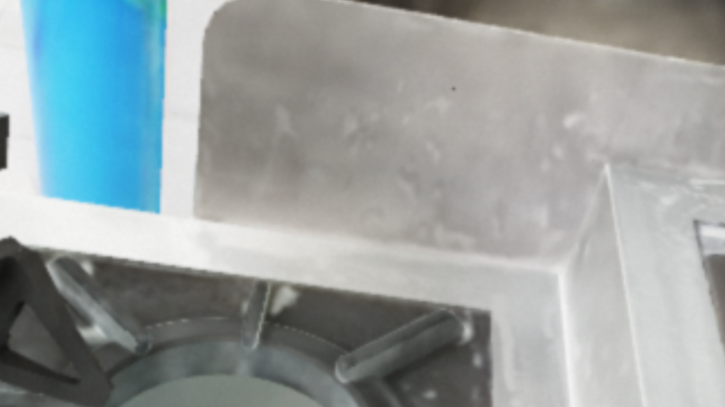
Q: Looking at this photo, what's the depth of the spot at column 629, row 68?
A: Around 73.6 cm.
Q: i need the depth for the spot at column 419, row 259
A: Around 83.2 cm.
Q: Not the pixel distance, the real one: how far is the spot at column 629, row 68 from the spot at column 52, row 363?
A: Around 38.7 cm.
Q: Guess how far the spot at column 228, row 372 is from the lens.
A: Around 74.5 cm.
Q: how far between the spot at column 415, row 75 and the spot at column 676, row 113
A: Around 16.8 cm.
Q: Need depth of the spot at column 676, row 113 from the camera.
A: Around 75.2 cm.
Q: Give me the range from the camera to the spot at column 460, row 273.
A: Around 82.6 cm.
